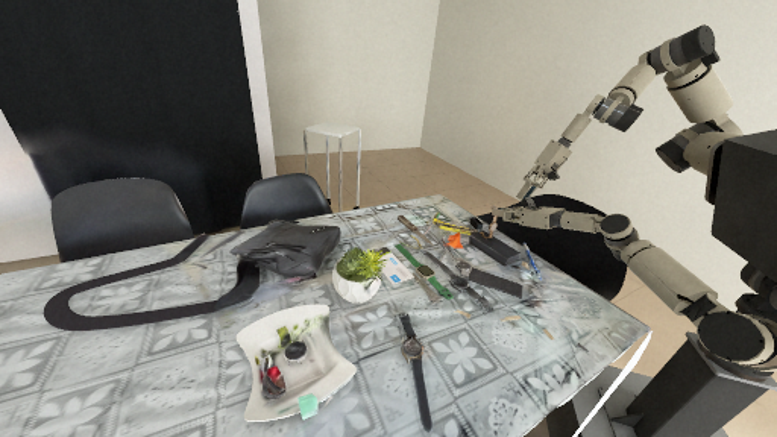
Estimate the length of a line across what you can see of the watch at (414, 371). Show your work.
Actual span ~ 22.5 cm
Edges: (407, 312), (421, 421)
Apparent span = sqrt((421 - 407)**2 + (421 - 312)**2) = 110 px
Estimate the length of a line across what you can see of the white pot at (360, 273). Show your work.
Actual span ~ 12.9 cm
Edges: (349, 301), (364, 250)
Apparent span = sqrt((364 - 349)**2 + (301 - 250)**2) = 53 px
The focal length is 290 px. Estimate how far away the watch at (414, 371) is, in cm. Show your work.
Distance = focal length * actual span / apparent span = 290 * 22.5 / 110 = 59.3 cm
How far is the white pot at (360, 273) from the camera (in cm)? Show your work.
Distance = focal length * actual span / apparent span = 290 * 12.9 / 53 = 70.6 cm
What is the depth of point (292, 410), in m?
0.47
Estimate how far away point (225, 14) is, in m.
1.72
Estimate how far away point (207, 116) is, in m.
1.92
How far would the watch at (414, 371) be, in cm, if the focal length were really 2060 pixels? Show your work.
Distance = focal length * actual span / apparent span = 2060 * 22.5 / 110 = 421.4 cm
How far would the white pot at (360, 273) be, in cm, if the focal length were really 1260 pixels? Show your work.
Distance = focal length * actual span / apparent span = 1260 * 12.9 / 53 = 306.7 cm
